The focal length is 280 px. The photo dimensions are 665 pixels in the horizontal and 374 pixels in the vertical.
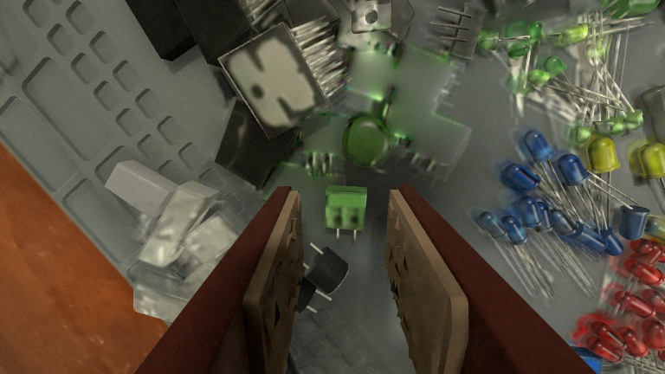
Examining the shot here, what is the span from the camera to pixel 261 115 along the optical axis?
0.258 feet

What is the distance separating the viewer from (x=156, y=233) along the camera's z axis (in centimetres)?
9.1

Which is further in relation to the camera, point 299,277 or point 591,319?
point 591,319

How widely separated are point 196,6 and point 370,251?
0.086 m

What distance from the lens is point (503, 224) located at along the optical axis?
0.082 meters

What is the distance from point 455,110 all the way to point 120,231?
0.405ft

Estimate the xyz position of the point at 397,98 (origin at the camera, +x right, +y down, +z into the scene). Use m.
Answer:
(0.019, -0.026, 0.081)

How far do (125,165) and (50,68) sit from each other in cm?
4.2

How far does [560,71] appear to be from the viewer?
71 millimetres

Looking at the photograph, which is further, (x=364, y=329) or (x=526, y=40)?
(x=364, y=329)

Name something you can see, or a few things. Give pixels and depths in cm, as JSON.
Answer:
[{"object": "green terminal", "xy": [342, 204], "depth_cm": 8.3}, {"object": "amplifier chip", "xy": [281, 92], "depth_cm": 7.6}, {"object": "green disc", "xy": [357, 141], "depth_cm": 8.0}, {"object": "red led", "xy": [636, 305], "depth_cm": 8.3}, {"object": "silvery grey block", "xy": [174, 226], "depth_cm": 9.0}, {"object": "green led", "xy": [553, 64], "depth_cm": 7.1}]

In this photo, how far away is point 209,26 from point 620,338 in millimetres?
150

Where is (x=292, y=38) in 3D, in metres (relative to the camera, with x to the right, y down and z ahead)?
(-0.010, -0.038, 0.072)

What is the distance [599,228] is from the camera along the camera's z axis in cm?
8.1

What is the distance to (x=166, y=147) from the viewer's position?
9.3 centimetres

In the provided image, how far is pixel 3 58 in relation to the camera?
93 mm

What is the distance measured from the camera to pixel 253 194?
94 mm
